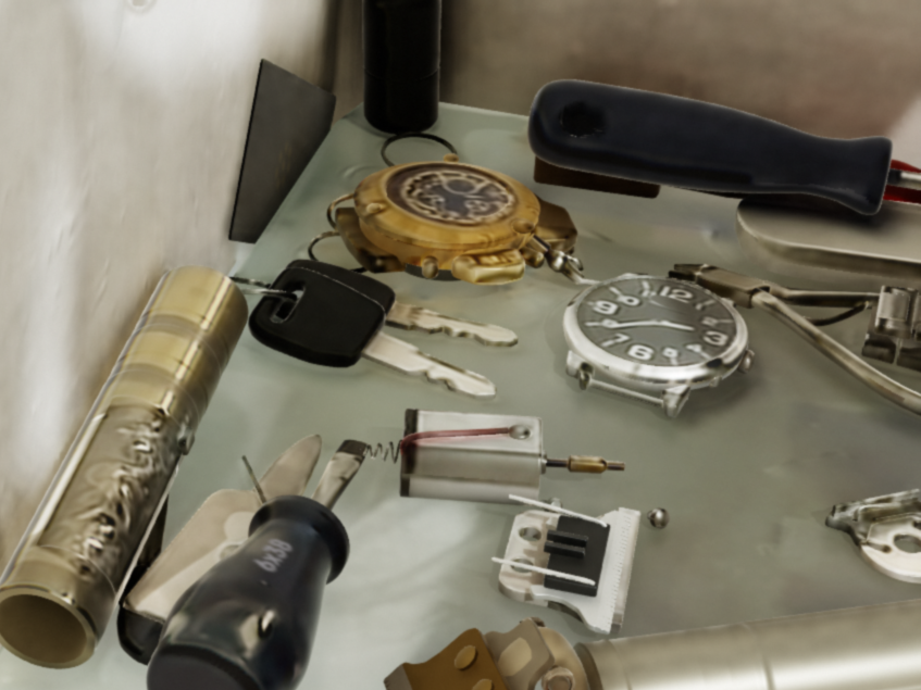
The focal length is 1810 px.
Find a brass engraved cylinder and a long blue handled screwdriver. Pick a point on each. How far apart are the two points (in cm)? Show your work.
Brass engraved cylinder: pixel (97, 562), depth ≈ 34.9 cm
Long blue handled screwdriver: pixel (659, 130), depth ≈ 47.4 cm
Gap across the image ≈ 16.5 cm
Depth gap = 47.4 − 34.9 = 12.5 cm
Total distance = √(gap across the image² + depth gap²) = √(16.5² + 12.5²) = 20.7 cm
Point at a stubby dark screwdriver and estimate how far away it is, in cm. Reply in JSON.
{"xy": [199, 684], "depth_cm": 32.5}
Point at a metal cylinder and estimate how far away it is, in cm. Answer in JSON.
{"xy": [743, 677], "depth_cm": 32.8}
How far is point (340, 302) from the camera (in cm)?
44.5
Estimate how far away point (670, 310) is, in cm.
44.6
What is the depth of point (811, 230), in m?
0.470
